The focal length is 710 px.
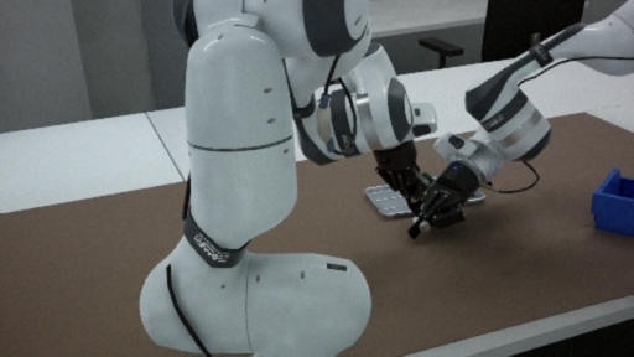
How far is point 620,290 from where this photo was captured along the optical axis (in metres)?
1.189

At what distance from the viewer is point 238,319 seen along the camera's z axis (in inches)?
29.24

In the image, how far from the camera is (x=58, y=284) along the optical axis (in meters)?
1.299

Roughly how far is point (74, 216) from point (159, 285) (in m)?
0.877

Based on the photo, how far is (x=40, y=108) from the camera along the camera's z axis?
111.90 inches

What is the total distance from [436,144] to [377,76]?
0.376 metres

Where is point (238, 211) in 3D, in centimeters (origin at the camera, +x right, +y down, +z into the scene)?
(-7.8, 3.2, 70.3)

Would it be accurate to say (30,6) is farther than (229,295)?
Yes

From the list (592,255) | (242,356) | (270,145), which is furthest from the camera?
(592,255)

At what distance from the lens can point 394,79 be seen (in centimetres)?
112.6

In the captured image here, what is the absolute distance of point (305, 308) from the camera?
2.418 ft

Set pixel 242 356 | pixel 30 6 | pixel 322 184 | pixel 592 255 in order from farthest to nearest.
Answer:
pixel 30 6, pixel 322 184, pixel 592 255, pixel 242 356

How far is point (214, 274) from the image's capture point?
2.395 ft

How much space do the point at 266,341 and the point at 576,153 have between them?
1.229m

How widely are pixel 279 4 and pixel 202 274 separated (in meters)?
0.284

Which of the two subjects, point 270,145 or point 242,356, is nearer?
point 270,145

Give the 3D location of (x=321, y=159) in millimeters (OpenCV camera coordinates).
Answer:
(7, -30, 1117)

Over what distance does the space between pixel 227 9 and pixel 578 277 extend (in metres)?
0.822

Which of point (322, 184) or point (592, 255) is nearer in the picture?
point (592, 255)

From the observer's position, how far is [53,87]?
2.832 metres

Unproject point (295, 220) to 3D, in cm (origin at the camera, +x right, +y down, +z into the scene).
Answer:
(-4.5, 8.7, 148.8)

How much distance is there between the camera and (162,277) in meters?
0.762

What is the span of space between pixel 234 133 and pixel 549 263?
0.804m
